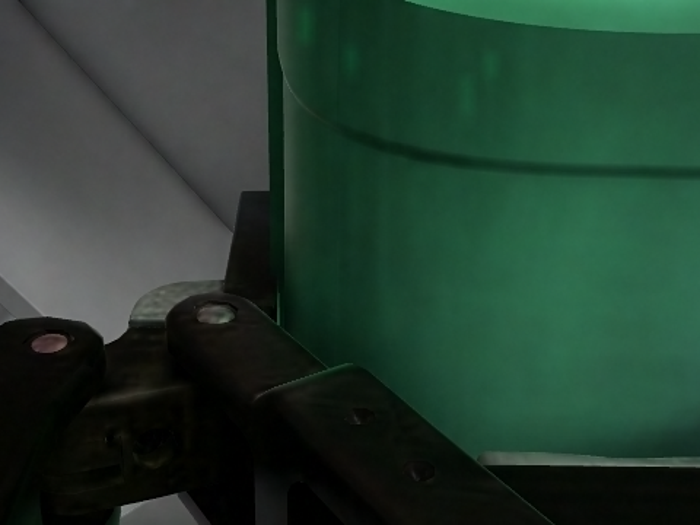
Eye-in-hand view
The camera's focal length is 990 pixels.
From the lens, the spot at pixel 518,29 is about 9.0 cm away.
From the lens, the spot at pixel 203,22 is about 59.0 cm away.
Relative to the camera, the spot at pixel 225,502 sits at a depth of 12.0 cm.
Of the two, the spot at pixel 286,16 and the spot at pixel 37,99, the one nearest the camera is the spot at pixel 286,16.
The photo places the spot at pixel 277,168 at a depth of 12.3 cm.
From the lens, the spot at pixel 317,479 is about 8.9 cm away.
